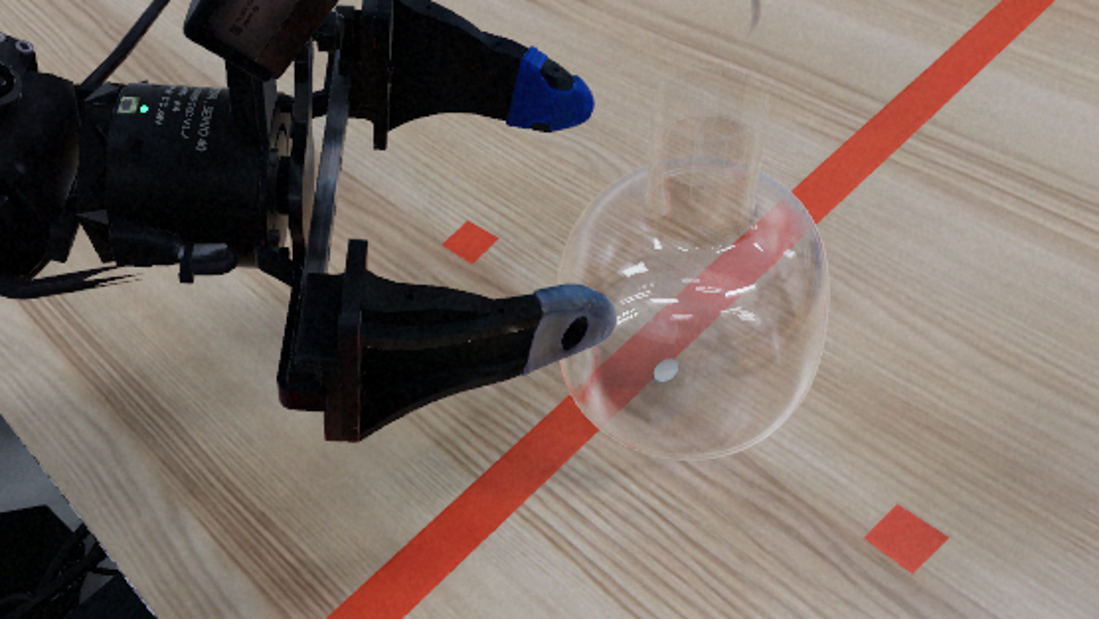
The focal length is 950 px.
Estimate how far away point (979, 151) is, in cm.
42.8
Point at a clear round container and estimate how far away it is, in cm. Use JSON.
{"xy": [708, 370], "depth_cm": 30.2}
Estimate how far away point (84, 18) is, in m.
0.623
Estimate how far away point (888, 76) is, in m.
0.467
